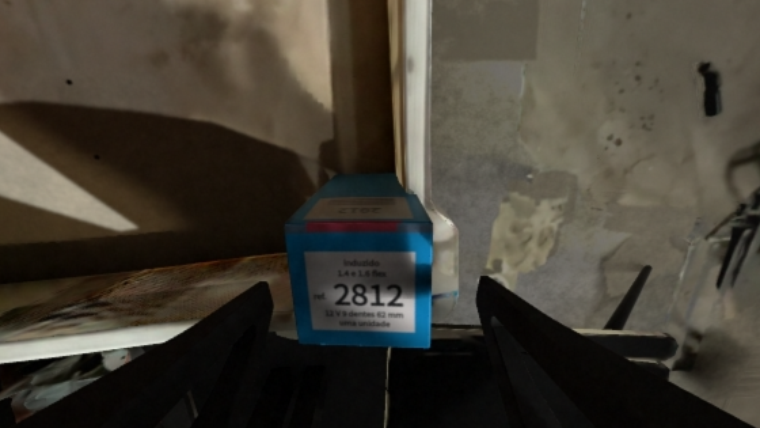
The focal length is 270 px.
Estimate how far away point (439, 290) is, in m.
0.175
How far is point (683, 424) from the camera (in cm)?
4.2
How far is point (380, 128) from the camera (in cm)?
22.9
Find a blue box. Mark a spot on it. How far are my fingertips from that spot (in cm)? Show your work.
Where the fingertips would meet: pixel (375, 291), depth ≈ 10.7 cm
Blue box: pixel (344, 262), depth ≈ 11.7 cm
Forward = object depth − fingertip depth = 11.7 − 10.7 = 1.0 cm
Right of the fingertips ≈ -1.4 cm
Down from the fingertips ≈ -0.9 cm
Distance = √(forward² + right² + down²) = √(1.0² + (-1.4)² + (-0.9)²) = 1.9 cm
